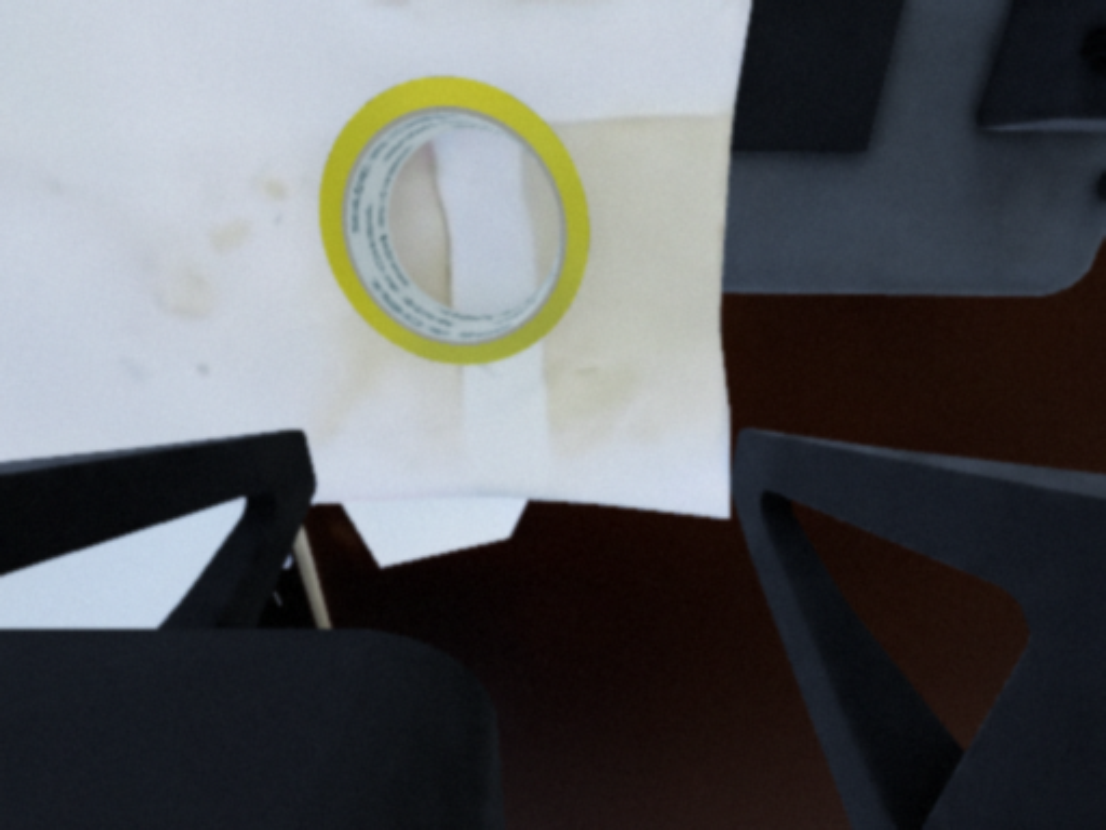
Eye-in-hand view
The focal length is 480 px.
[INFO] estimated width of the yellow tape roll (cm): 9.5
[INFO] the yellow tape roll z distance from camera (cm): 15.8
